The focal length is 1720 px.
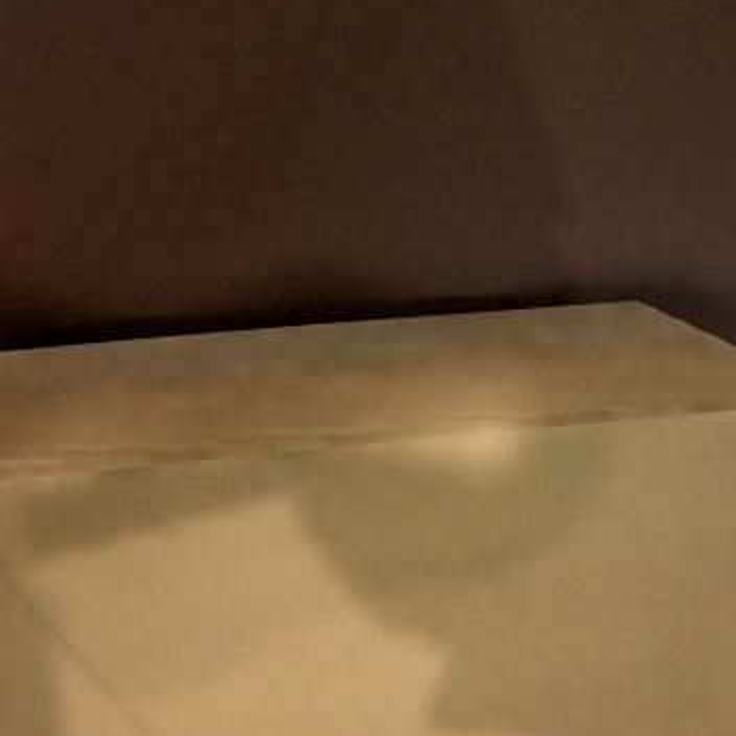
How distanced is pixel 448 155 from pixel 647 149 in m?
0.023

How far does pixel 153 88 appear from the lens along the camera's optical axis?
0.605 ft

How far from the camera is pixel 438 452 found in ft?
0.489

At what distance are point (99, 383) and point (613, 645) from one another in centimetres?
5.5

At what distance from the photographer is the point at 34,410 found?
0.157 meters

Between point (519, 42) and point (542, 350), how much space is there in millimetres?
37

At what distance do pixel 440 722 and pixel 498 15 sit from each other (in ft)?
0.252

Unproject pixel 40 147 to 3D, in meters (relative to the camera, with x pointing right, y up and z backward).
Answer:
(-0.034, 0.023, -0.184)

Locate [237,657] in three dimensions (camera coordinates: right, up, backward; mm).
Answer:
(-12, -26, -152)

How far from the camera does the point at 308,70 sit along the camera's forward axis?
18.7cm

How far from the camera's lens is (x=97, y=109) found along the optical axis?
0.184 metres

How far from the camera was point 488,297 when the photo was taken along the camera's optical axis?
0.655ft

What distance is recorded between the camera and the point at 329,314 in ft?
0.645

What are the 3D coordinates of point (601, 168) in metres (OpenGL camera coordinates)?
(0.026, 0.022, -0.197)

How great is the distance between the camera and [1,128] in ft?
0.600

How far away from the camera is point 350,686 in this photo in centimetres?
15.6
